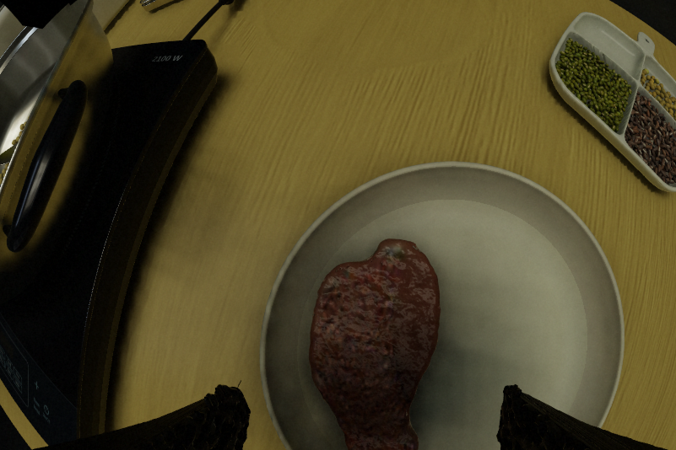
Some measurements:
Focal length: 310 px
How far must the end effector travel sideways and vertically to aim directly at the white divided dish at (657, 110), in centimeters? Return JSON. Positive means left and up.
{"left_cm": -26.1, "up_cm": 15.3}

sideways and vertical correction to aim the gripper at the surface at (361, 249), in centimeters? Return JSON. Use signs: + is left and up.
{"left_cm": 0.9, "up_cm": 2.3}

teleop check: sideways distance from claw to the red raw meat slice at (360, 346), in centimeters? Return JSON. Positive means left.
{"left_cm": 0.7}

Camera view: the surface at (171, 277) left or right of the gripper? Return JSON.
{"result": "left"}

What forward distance along the gripper's axis separates the fingertips from the surface at (171, 277), in centimeters? Return JSON.
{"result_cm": 10.3}

